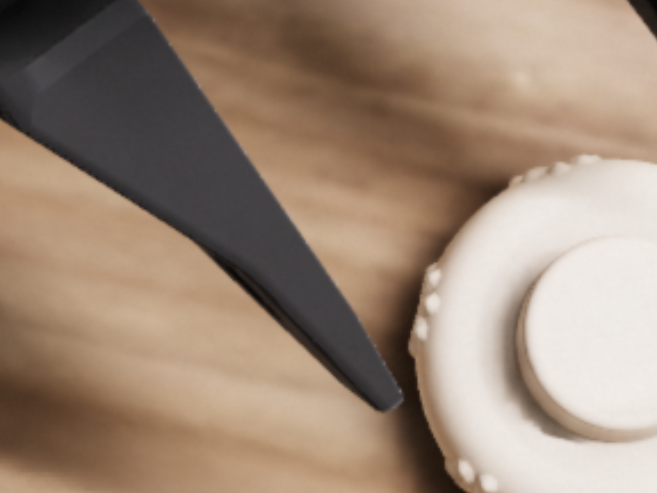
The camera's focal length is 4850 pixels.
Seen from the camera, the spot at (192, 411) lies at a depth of 64.6 centimeters.
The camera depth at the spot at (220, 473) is 64.4 centimeters.
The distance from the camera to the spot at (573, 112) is 65.5 centimeters.
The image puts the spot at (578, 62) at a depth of 65.6 centimeters.
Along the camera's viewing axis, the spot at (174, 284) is 64.9 centimeters out.
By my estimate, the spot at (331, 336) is 58.1 centimeters from the camera.
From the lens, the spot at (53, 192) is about 65.1 centimeters away.
